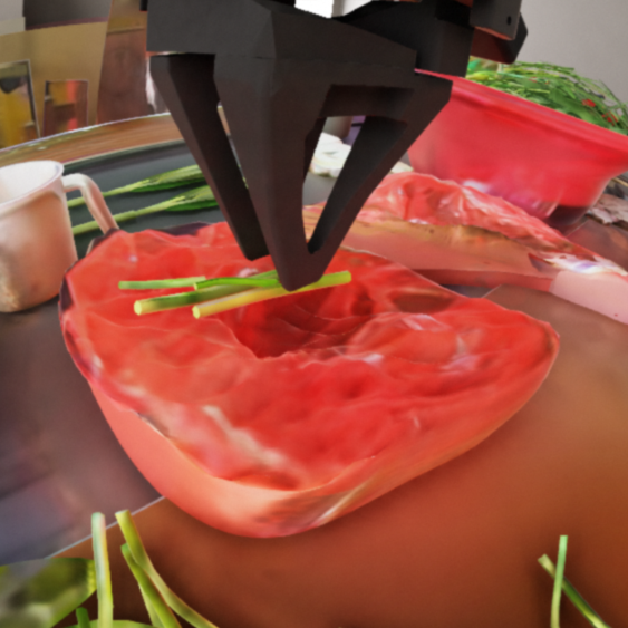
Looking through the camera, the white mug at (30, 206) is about 16.6 cm away.
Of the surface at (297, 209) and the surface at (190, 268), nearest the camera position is the surface at (297, 209).
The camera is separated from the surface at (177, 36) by 8.7 cm.
